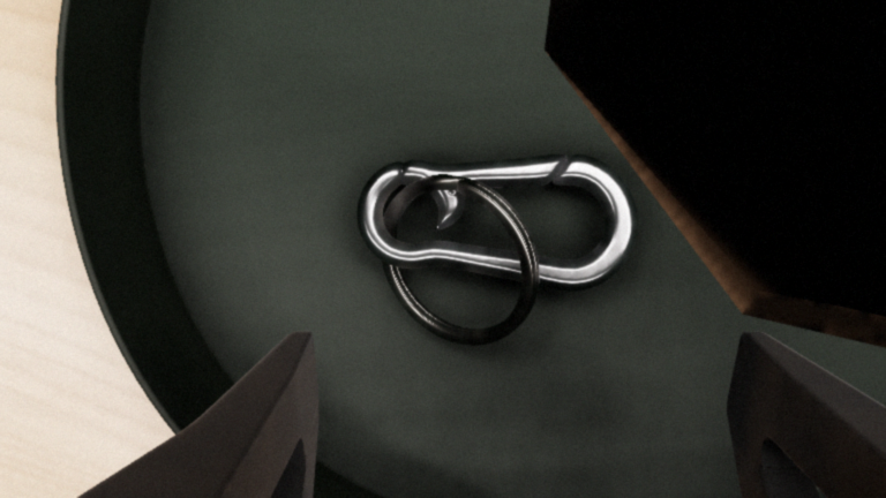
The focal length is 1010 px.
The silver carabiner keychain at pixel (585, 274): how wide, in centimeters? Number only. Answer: 3.0
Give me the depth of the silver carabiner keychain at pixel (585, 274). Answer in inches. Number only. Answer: 6.6
